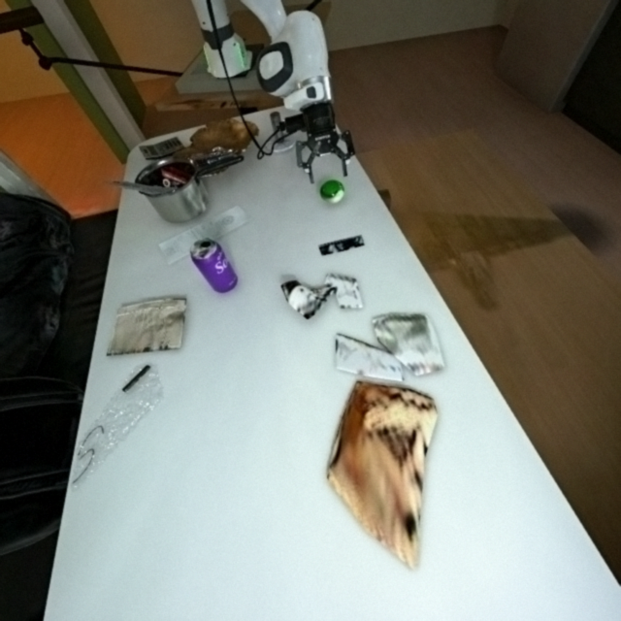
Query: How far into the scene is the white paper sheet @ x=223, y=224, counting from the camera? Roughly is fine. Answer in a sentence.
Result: It's roughly 79 centimetres from the lens.
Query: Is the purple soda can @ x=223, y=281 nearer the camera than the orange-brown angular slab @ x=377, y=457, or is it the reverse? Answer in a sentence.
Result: The orange-brown angular slab is closer.
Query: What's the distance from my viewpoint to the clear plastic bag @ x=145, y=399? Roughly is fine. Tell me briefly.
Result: About 54 centimetres from the camera.
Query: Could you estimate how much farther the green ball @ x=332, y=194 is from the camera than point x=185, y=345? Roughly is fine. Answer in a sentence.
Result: The green ball @ x=332, y=194 is 14 centimetres farther back.
